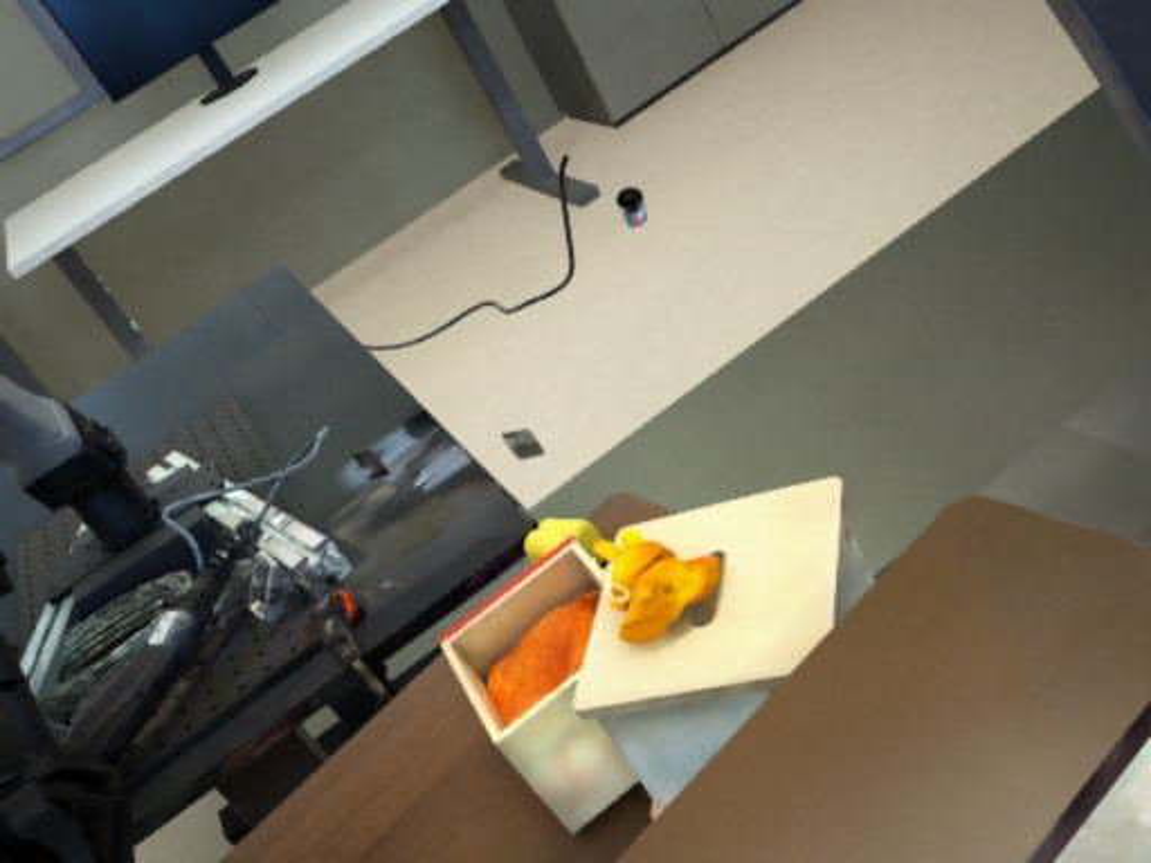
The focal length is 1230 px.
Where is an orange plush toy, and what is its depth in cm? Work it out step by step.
Location: (648, 587)
Edges: (607, 595), (719, 560)
Size in the image = √((719 - 607)² + (595 - 560)²) = 117 px
Actual size ≈ 6.7 cm
Distance = focal length × actual size / size in the image = 1230 × 6.7 / 117 = 70.4 cm
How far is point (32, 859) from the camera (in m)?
0.692
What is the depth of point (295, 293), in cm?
174.4
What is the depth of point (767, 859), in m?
0.517
